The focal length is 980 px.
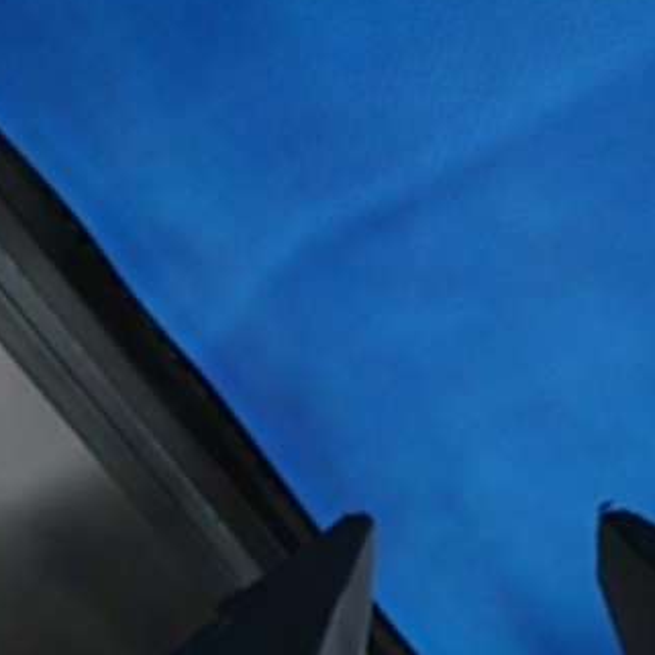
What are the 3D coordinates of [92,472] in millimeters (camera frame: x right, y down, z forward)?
(-49, 30, 215)

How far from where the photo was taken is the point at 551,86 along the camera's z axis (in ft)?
0.523

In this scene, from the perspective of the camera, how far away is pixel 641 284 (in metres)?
0.174

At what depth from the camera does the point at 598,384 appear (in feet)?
0.609

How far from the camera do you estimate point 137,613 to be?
23.4 centimetres

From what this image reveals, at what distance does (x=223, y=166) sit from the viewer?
0.559 ft

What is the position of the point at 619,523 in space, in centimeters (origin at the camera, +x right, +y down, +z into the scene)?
(3.5, 2.3, 11.6)

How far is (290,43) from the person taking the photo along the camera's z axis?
16.2 cm

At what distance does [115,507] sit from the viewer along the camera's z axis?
0.219 m

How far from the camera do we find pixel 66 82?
15.8cm

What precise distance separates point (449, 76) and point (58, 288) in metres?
0.076

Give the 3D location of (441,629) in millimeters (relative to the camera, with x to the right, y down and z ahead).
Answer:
(24, 61, 202)

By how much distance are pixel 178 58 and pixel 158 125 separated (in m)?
0.012

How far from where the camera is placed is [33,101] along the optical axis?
0.157 m
